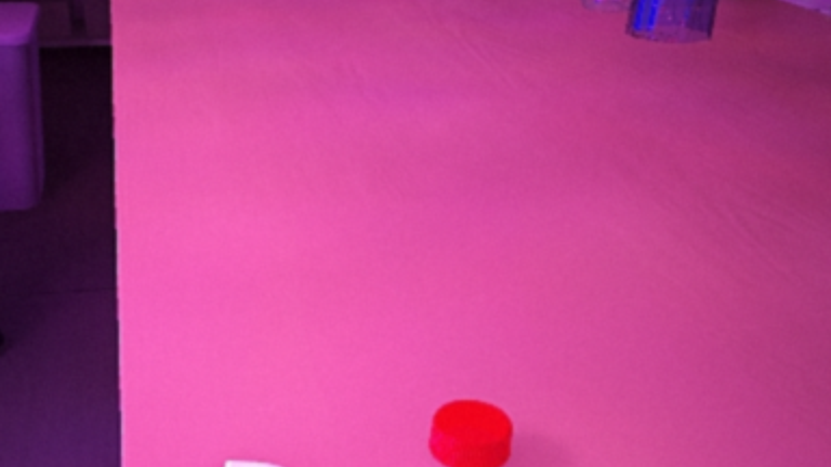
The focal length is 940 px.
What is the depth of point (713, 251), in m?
0.522
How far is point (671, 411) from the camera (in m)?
0.389
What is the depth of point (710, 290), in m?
0.482
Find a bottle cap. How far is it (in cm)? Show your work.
Location: (455, 431)
Edges: (430, 432), (510, 440)
Apparent size = sqrt((510 - 430)**2 + (440 - 432)**2) = 80 px
Real size ~ 3.0 cm
Distance = focal length * real size / apparent size = 940 * 3.0 / 80 = 35.2 cm
